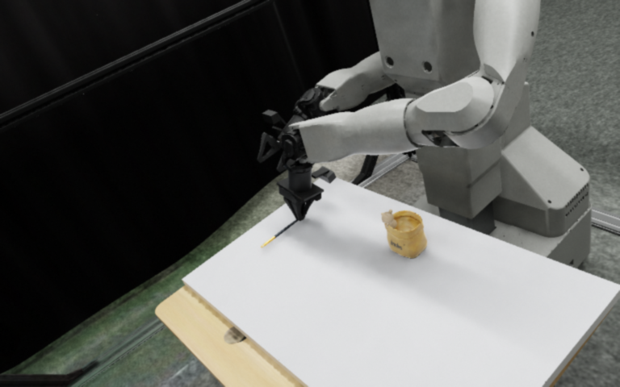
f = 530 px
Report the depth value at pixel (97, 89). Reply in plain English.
Pixel (97, 89) sits about 1885 mm away.
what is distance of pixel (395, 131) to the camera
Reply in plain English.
That's 1004 mm.
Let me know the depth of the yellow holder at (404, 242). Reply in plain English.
It's roughly 1132 mm from the lens.
